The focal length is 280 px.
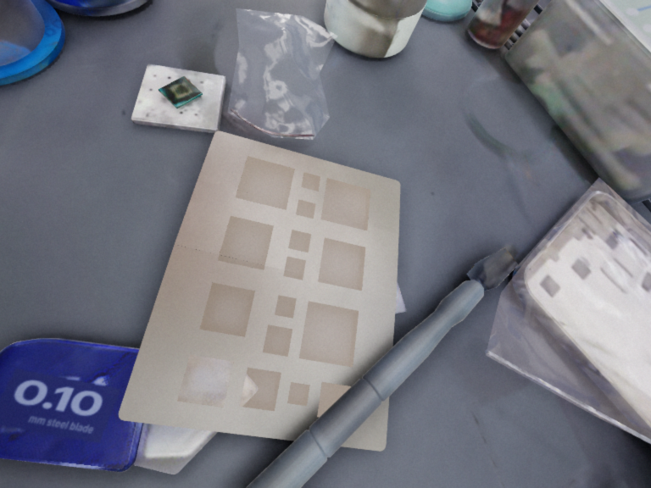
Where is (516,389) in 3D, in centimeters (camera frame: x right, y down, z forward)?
(7.1, 5.5, 11.1)

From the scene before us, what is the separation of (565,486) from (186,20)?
9.90 inches

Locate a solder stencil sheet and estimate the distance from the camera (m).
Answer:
(204, 326), 0.087 m

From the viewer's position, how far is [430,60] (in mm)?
163

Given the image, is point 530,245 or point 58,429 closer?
point 58,429

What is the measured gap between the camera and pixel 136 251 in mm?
96

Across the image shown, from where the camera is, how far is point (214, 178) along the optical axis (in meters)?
0.103

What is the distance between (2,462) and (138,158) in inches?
4.04

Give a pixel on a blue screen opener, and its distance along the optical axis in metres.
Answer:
(54, 385), 0.075 metres

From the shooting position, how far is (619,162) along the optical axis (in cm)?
15.0

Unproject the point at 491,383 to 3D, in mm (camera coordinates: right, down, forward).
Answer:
(61, 52, 109)

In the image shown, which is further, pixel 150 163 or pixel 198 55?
pixel 198 55

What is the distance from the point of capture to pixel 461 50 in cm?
17.2

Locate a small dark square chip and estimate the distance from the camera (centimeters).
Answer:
[182, 85], 11.7 centimeters

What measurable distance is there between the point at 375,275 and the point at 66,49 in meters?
0.167

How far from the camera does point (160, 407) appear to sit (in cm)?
7.8

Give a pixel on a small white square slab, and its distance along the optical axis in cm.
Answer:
(212, 102), 12.0 cm

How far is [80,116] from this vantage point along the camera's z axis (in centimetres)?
10.8

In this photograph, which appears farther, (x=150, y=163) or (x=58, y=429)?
(x=150, y=163)

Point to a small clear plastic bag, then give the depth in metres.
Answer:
(288, 61), 0.106 metres

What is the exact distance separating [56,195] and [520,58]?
240 mm

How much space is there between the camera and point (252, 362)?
0.088 metres
